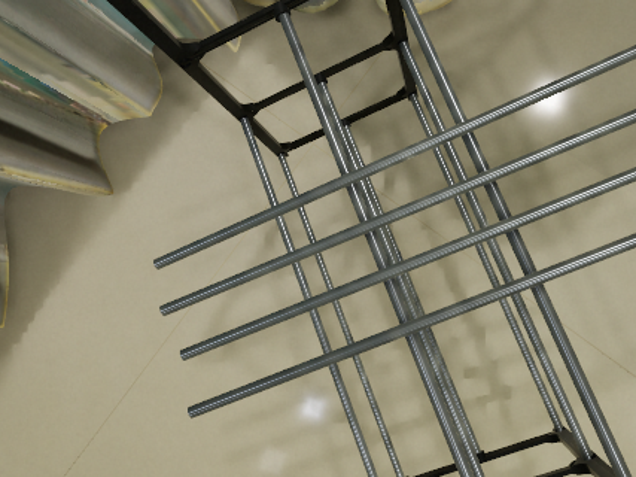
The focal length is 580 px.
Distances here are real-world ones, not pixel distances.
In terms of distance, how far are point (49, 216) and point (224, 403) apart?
0.68 meters

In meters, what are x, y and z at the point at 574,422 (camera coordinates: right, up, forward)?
(0.207, -0.149, 0.477)

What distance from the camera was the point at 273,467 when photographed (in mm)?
805

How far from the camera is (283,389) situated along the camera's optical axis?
81.5 centimetres

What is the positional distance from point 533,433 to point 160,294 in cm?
55.4

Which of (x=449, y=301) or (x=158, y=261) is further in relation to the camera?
(x=449, y=301)

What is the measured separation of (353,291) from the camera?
391mm

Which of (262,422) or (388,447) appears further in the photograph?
(262,422)

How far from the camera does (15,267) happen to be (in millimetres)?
950

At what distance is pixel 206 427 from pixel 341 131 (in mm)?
504

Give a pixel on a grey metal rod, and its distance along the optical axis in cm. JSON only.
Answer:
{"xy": [194, 352], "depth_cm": 41.0}

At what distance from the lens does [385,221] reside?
0.39m

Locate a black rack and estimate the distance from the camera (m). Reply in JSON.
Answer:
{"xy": [146, 24], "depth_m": 0.398}

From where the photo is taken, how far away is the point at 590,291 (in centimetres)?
73.7

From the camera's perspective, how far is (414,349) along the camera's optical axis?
384 millimetres

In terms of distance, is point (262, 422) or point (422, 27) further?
point (262, 422)

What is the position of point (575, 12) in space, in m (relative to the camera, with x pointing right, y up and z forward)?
(0.341, 0.299, 0.782)

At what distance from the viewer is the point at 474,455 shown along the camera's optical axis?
1.609 feet

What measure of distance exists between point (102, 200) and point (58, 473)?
43.2 cm
